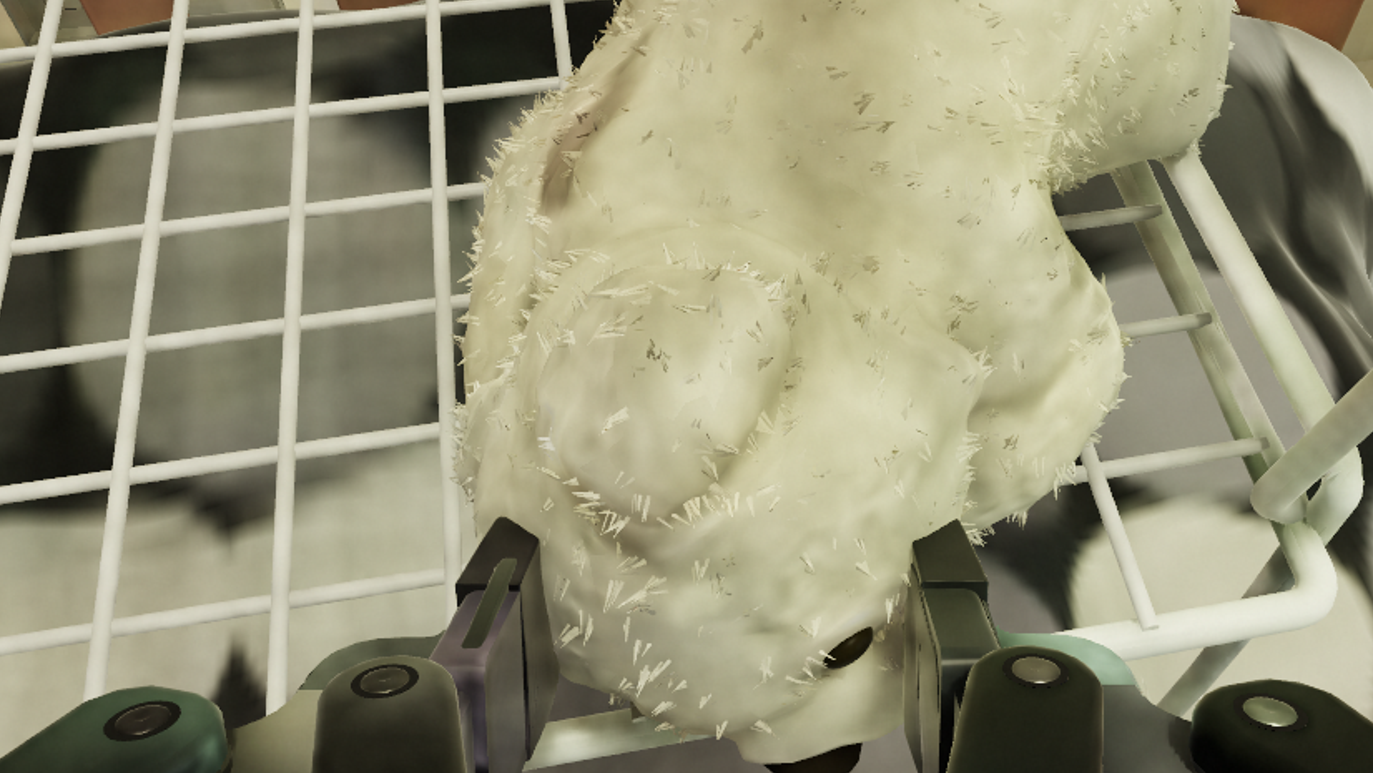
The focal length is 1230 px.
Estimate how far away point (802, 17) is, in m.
0.156
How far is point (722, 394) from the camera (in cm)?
11.5
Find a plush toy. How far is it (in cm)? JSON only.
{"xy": [767, 368], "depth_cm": 12.0}
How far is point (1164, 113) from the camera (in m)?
0.211
